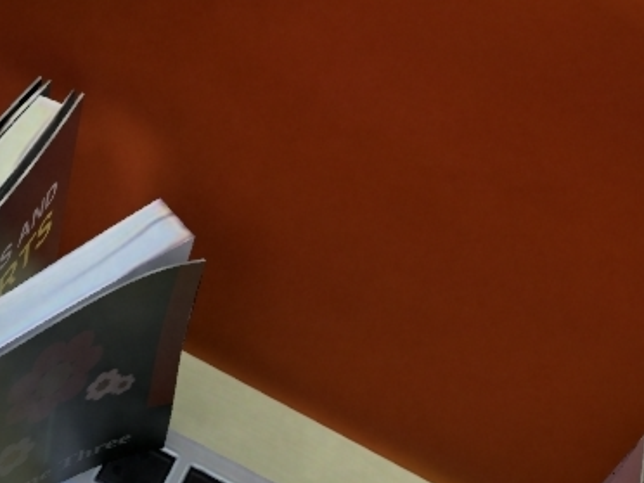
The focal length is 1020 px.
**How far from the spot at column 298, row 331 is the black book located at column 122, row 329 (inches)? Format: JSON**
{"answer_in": 6.1}

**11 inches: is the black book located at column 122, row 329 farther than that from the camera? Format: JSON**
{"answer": true}

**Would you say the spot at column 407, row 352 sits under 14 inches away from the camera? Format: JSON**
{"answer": false}

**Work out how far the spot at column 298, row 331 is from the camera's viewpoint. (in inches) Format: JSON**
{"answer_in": 23.6}

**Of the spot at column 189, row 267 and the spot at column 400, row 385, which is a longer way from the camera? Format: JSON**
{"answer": "spot at column 400, row 385"}

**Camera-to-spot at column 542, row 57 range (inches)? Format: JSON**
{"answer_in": 15.7}

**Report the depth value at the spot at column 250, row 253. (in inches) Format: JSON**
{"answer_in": 22.1}

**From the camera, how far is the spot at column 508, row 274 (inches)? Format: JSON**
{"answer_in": 19.5}

